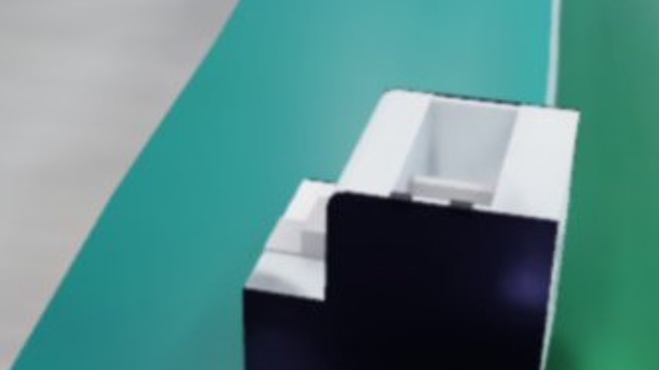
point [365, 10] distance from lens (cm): 131.4
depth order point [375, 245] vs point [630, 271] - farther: point [630, 271]
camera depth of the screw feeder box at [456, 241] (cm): 67.6
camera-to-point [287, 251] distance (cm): 75.8
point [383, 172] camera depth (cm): 69.9
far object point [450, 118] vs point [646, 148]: point [646, 148]
